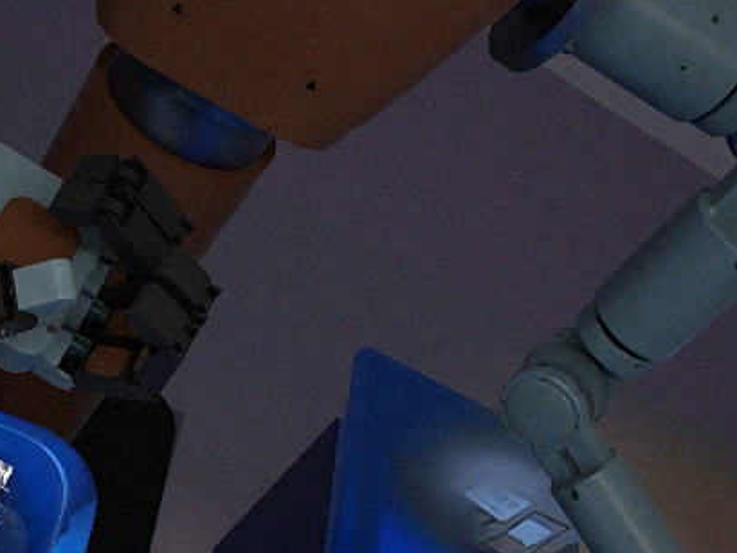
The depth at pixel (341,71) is 0.75 m.
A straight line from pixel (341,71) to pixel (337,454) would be 0.79 m long.
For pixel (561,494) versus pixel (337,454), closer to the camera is pixel (561,494).
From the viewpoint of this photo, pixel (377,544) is 1.39 m away.
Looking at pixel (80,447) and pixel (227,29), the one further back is pixel (80,447).
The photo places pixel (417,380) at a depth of 1.48 m.
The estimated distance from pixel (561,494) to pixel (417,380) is 0.58 m.
